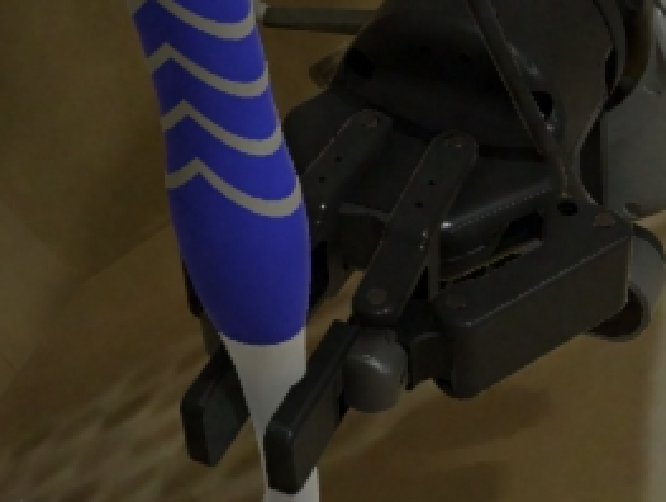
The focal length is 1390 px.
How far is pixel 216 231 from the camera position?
27.8 centimetres

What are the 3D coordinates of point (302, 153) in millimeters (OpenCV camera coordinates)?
(-8, -27, 383)

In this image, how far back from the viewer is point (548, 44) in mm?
386

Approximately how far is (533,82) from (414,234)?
6.4cm

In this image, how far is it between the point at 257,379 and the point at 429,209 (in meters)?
0.066

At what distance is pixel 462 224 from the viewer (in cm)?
36.0

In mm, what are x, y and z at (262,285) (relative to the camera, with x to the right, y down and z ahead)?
(-14, 7, 288)

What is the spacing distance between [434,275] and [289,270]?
80 millimetres

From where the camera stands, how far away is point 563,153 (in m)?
0.385

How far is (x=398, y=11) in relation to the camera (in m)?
0.390

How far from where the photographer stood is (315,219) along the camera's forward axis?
0.357 metres

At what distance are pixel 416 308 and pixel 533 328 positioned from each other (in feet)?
0.097

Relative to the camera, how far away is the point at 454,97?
392 mm

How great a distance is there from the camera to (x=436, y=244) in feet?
1.162

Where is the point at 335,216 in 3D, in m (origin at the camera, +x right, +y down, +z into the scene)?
(0.001, -0.009, 0.362)

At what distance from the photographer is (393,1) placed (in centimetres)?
40.1
